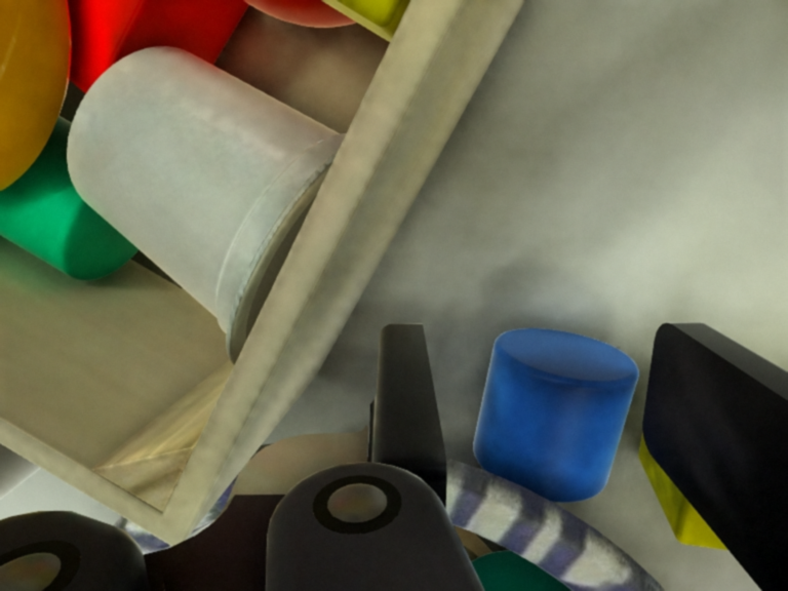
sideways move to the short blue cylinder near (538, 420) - right: 0.5 cm
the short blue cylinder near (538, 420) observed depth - 9.6 cm
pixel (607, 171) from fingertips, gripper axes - right: 2.3 cm, up: 3.2 cm, forward: 3.6 cm
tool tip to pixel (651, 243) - 5.1 cm
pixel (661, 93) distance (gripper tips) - 6.6 cm
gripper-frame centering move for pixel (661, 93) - right: 3.1 cm, up: 4.7 cm
